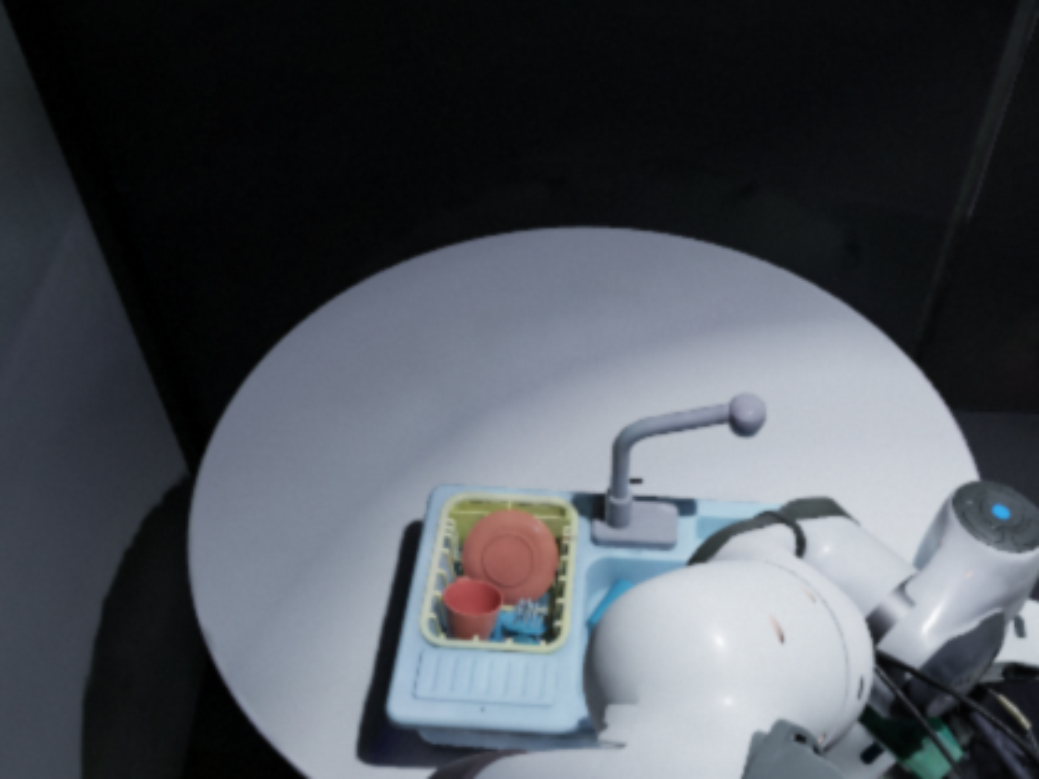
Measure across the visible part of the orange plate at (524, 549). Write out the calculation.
True size ≈ 9.6 cm
Edges: (473, 525), (550, 583)
Size in pixels = √((550 − 473)² + (583 − 525)²) = 96 px
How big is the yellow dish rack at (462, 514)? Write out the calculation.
True size ≈ 14.1 cm
Edges: (429, 566), (575, 578)
Size in pixels = √((575 − 429)² + (578 − 566)²) = 146 px
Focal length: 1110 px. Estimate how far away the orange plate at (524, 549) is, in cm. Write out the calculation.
Distance from the camera = focal length × true size / size in pixels = 1110 × 9.6 / 96 = 111.0 cm
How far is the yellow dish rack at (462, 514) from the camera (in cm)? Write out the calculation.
Distance from the camera = focal length × true size / size in pixels = 1110 × 14.1 / 146 = 107.2 cm
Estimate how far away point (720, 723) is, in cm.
46.6
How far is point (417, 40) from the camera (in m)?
1.66
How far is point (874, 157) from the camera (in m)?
1.86
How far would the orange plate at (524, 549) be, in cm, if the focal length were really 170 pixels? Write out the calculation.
Distance from the camera = focal length × true size / size in pixels = 170 × 9.6 / 96 = 17.0 cm
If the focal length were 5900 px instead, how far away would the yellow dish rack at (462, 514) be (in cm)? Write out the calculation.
Distance from the camera = focal length × true size / size in pixels = 5900 × 14.1 / 146 = 569.8 cm
